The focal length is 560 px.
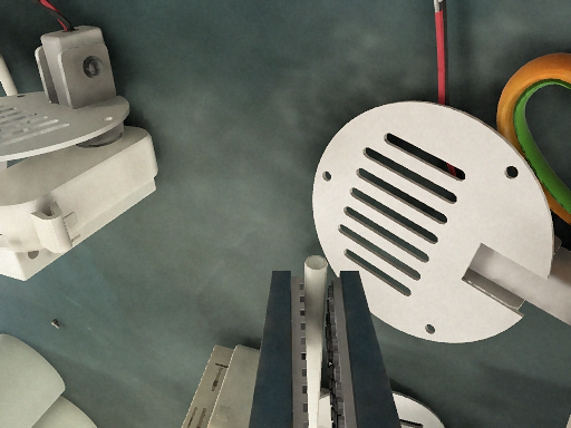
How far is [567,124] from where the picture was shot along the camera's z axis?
0.162 m

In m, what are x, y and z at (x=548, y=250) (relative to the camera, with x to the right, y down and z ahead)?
(0.075, 0.010, 0.159)

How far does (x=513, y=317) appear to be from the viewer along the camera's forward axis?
0.172m

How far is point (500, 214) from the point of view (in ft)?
0.537

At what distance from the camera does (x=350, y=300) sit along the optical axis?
13.1 cm

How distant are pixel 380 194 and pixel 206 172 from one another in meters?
0.093

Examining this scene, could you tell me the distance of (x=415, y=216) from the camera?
0.182m

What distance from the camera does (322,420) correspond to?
0.946 ft

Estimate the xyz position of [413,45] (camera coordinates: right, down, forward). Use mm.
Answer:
(39, -51, 169)

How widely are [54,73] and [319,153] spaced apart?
11.0 cm

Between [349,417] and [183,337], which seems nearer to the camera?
[349,417]

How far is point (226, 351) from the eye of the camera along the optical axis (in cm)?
32.4

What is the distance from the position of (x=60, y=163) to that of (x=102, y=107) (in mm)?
28

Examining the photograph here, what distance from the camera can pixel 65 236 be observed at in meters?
0.194

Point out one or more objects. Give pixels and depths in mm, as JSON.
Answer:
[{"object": "white fixture", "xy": [464, 290], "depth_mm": 180}]

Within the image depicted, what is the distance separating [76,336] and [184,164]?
26.1cm

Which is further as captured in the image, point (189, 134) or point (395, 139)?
point (189, 134)
